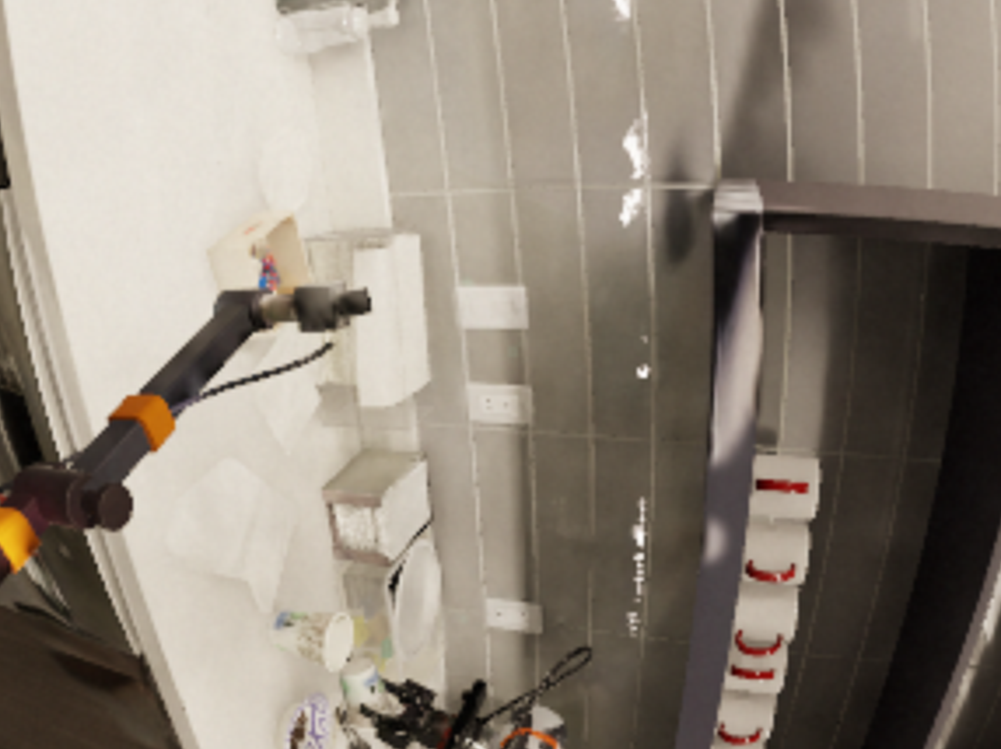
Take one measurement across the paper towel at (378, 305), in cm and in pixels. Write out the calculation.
Physical span: about 23.2 cm
Endpoints: (376, 248), (382, 405)
Span in pixels = sqrt((382 - 376)^2 + (405 - 248)^2) = 157 px
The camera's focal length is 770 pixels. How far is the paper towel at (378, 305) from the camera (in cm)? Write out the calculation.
Depth = focal length * physical span / span in pixels = 770 * 23.2 / 157 = 113.8 cm
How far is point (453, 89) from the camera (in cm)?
107.3
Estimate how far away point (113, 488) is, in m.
0.383
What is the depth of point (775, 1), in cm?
82.6
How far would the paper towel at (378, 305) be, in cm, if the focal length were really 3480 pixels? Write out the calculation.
Depth = focal length * physical span / span in pixels = 3480 * 23.2 / 157 = 514.2 cm
